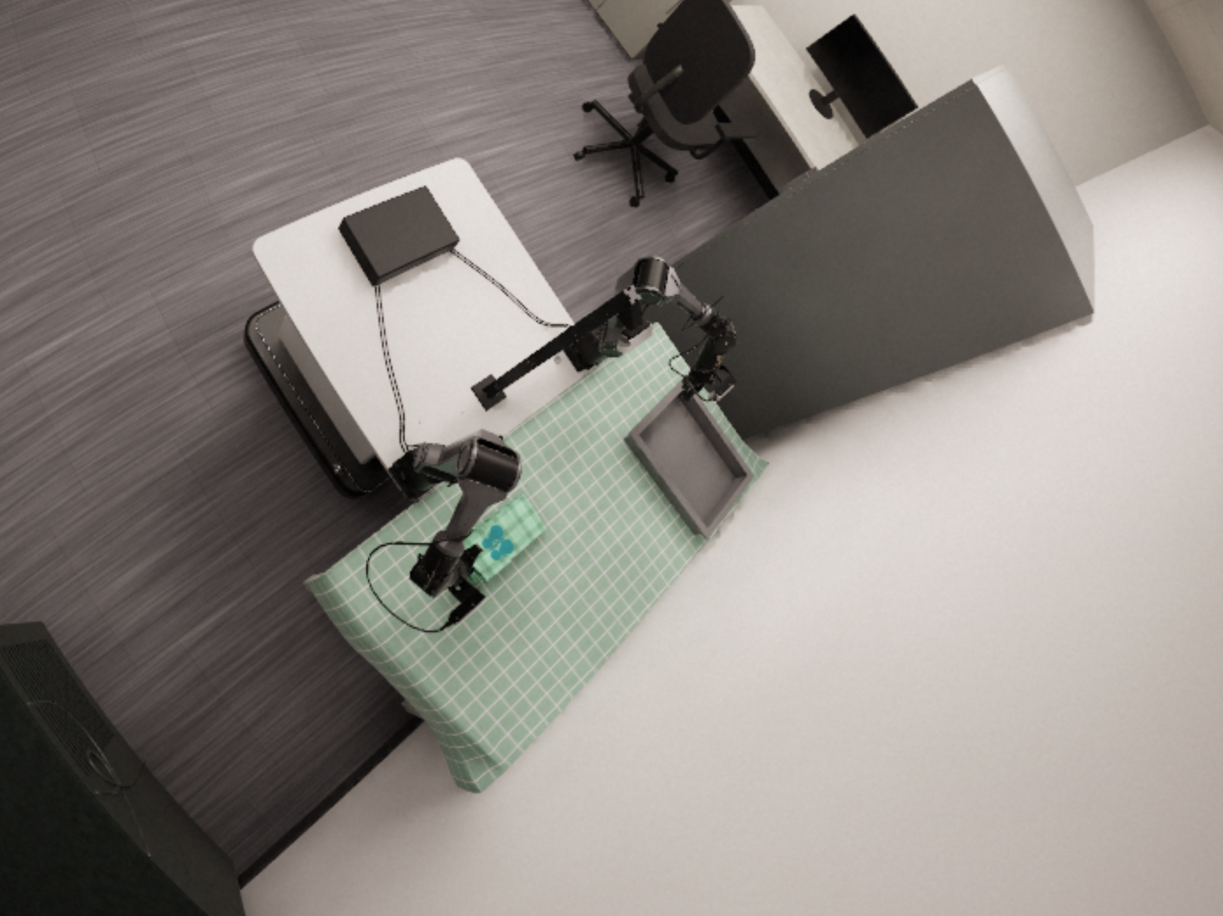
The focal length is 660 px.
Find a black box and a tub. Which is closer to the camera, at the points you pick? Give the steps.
Black box: at (409, 235), depth ~ 150.6 cm
Tub: at (689, 449), depth ~ 194.5 cm
Depths: 150.6 < 194.5
Answer: black box
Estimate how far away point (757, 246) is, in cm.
209.3
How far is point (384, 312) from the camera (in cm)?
147.3
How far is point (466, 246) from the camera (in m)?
1.669
